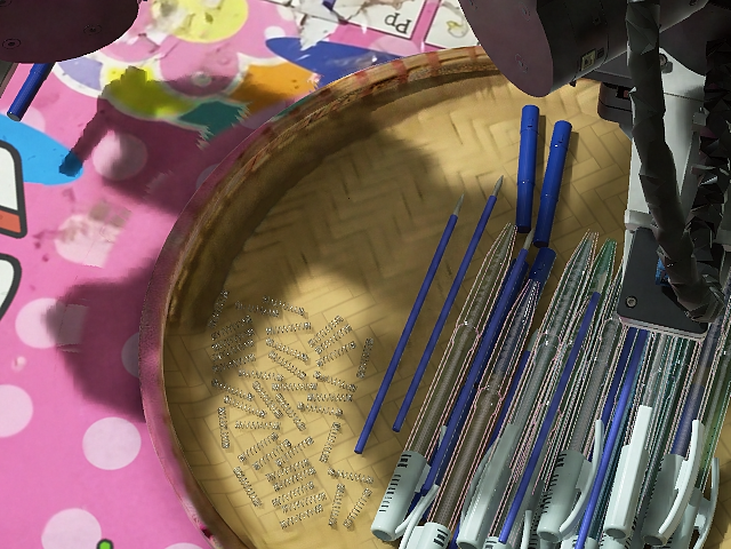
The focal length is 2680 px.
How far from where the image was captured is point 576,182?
3.492 ft

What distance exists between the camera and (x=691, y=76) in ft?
2.891

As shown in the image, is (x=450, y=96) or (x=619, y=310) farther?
(x=450, y=96)

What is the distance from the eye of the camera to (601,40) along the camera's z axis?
2.593ft

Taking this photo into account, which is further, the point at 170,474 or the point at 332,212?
the point at 332,212

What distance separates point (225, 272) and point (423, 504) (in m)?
0.129

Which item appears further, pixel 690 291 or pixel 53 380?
pixel 53 380

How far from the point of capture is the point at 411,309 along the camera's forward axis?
103.6 cm

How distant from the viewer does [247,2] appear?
3.656 feet

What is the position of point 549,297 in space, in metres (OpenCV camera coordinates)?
(0.071, 0.009, 1.038)

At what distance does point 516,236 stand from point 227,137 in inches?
4.91

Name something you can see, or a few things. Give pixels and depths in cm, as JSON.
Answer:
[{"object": "white capped clear pen barrel", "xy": [619, 512], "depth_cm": 95.9}]

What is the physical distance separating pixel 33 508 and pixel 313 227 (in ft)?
0.519

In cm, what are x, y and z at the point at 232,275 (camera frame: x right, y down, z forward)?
(-5.2, 0.0, 104.4)

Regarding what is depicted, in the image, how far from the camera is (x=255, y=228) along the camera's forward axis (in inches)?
41.54

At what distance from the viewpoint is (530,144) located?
1.066 meters

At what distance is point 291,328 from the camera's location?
103.2 cm

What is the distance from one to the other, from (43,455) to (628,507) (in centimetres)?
22.1
